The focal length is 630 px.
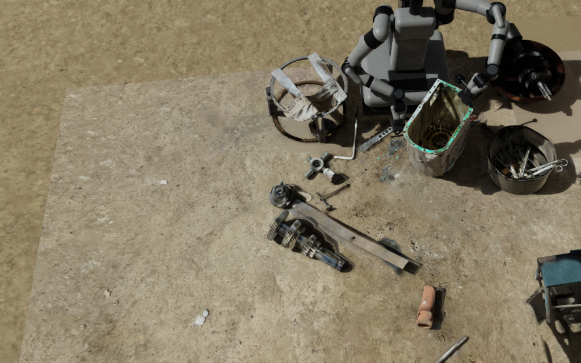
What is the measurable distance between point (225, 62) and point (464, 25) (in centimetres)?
146.4

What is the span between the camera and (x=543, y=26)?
12.448ft

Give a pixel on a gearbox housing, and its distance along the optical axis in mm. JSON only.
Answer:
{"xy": [433, 127], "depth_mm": 3415}

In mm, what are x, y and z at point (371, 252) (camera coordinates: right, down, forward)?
(403, 352, 3135)

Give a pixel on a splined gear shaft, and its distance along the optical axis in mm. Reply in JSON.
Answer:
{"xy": [532, 66], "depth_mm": 3371}

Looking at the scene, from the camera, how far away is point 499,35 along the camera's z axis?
9.431 feet

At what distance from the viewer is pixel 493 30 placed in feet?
9.507

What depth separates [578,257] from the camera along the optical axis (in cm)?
286.5

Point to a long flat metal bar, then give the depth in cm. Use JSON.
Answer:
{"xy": [319, 216], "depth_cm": 326.9}

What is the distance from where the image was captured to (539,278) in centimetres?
297.0

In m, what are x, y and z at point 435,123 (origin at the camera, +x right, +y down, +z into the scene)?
(0.783, -0.314, 3.424)

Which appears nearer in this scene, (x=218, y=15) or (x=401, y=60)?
(x=401, y=60)

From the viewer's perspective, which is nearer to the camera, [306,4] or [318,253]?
[318,253]

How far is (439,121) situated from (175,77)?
5.165 ft

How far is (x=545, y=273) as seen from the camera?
2.838 m

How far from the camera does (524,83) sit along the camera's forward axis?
11.426 ft

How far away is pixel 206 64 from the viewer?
3825 mm

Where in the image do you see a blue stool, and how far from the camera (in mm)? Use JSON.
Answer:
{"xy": [551, 273], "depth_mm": 2836}

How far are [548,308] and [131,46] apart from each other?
280.8 cm

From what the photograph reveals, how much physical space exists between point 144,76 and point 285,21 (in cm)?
92.4

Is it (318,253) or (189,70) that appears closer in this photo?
(318,253)
